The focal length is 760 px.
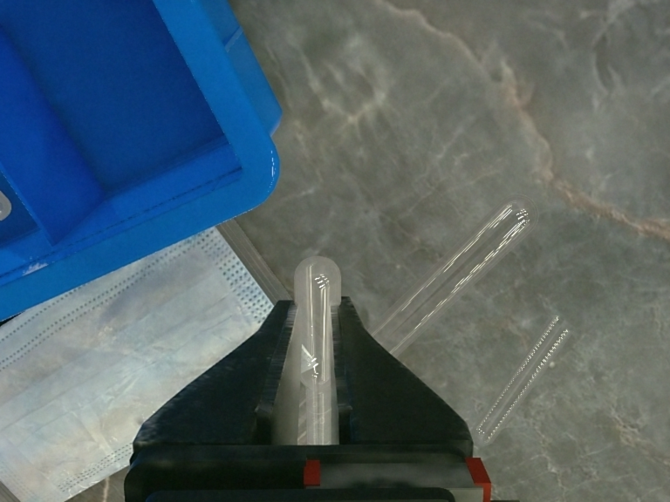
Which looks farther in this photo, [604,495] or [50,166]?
[604,495]

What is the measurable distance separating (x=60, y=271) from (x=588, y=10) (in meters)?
0.216

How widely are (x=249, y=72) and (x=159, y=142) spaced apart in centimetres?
5.8

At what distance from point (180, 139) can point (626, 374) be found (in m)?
0.233

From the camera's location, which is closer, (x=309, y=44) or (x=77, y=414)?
(x=309, y=44)

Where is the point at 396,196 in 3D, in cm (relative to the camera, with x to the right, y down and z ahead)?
(2.6, -2.3, 32.6)

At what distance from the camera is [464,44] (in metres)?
0.299

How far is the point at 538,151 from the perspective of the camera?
0.317m

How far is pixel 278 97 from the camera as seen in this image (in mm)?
309

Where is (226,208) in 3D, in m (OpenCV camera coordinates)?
(-0.034, -0.013, 0.237)

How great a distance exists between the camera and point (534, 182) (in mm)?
323

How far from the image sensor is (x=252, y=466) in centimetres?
12.9

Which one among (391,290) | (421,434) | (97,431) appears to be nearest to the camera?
(421,434)

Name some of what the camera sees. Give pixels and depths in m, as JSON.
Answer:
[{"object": "large clear test tube", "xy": [501, 218], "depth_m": 0.313}, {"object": "clear glass tube", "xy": [543, 353], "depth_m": 0.344}]

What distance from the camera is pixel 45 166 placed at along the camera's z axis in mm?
284

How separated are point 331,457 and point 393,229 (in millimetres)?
209

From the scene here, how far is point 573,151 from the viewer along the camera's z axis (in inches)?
12.49

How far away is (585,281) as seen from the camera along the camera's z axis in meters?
0.342
